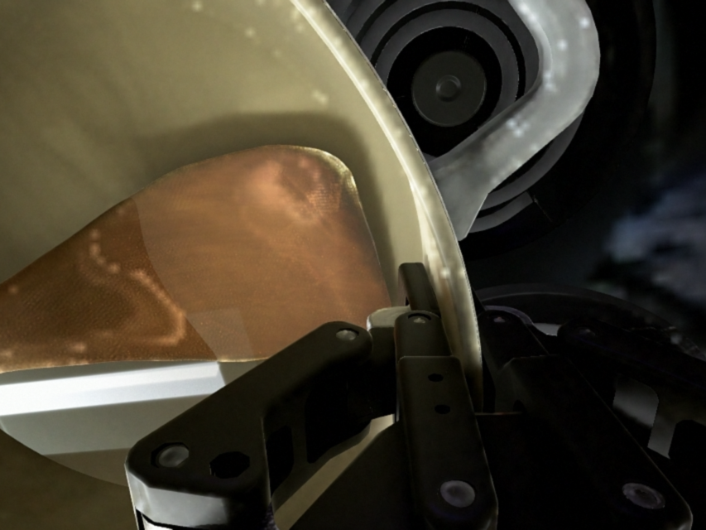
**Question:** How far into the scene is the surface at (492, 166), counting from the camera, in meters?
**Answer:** About 0.090 meters from the camera.

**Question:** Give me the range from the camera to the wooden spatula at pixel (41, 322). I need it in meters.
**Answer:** Its depth is about 0.179 meters.

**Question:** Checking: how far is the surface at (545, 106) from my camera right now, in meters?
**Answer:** Around 0.085 meters.

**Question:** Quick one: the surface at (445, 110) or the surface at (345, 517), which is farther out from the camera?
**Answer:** I'd go with the surface at (445, 110).

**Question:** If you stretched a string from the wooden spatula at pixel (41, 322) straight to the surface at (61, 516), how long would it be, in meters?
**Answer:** Just about 0.099 meters.

